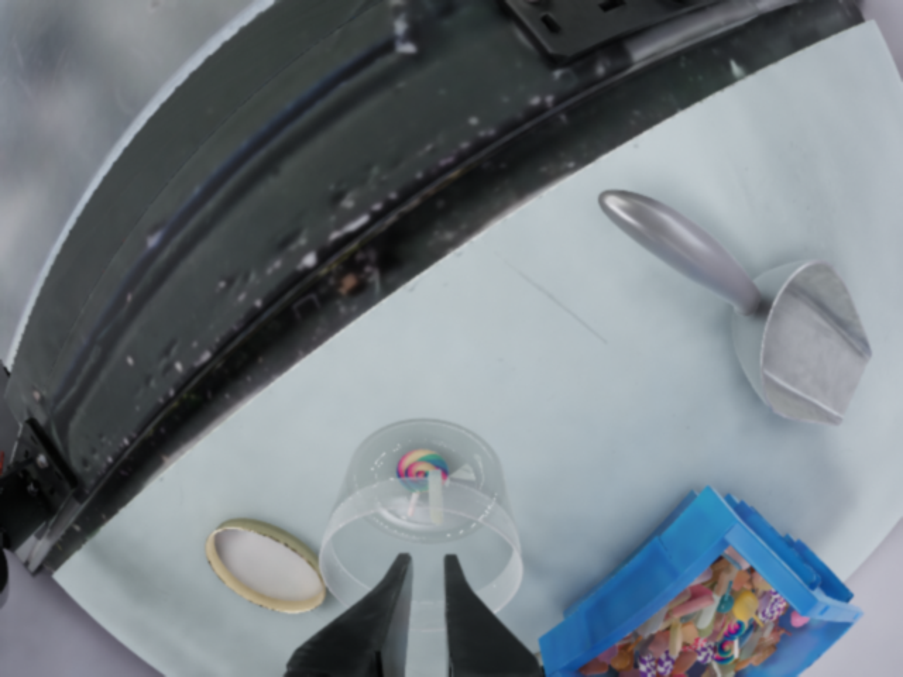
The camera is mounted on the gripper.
<question>I'm teleoperating. How do I nudge the gripper in its own frame to get to the silver metal scoop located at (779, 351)?</question>
<answer>right: 19.8 cm, up: 9.7 cm, forward: 1.6 cm</answer>
<question>I'm teleoperating. How do I nudge the gripper in its own frame to get to point (655, 282)?</question>
<answer>right: 10.7 cm, up: 13.1 cm, forward: 1.2 cm</answer>
<question>I'm teleoperating. How do I nudge the gripper in its own frame to get to point (721, 327)?</question>
<answer>right: 15.4 cm, up: 11.1 cm, forward: 2.1 cm</answer>
<question>I'm teleoperating. How do I nudge the gripper in its own frame to get to point (250, 387)?</question>
<answer>left: 10.1 cm, up: 8.1 cm, forward: 4.4 cm</answer>
